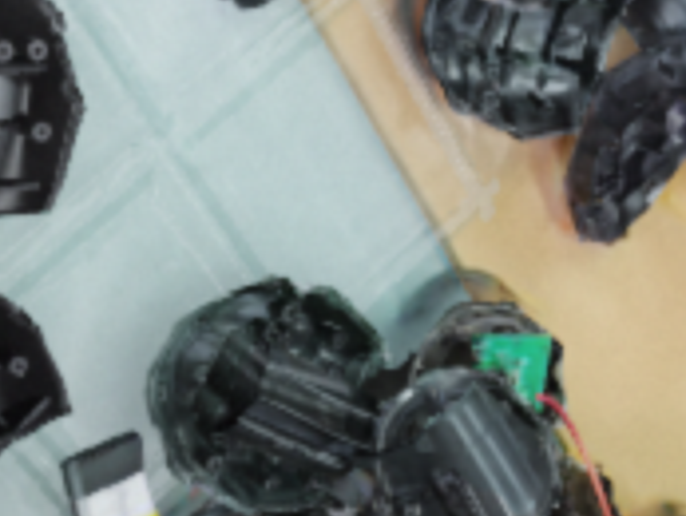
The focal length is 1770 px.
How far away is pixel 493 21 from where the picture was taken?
17.38 inches

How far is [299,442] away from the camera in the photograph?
42.7 cm

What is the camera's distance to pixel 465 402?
0.427 m

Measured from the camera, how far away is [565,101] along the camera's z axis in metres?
0.463

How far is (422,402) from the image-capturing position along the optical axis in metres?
0.446

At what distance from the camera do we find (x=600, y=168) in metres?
0.458

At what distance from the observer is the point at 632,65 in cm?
46.1
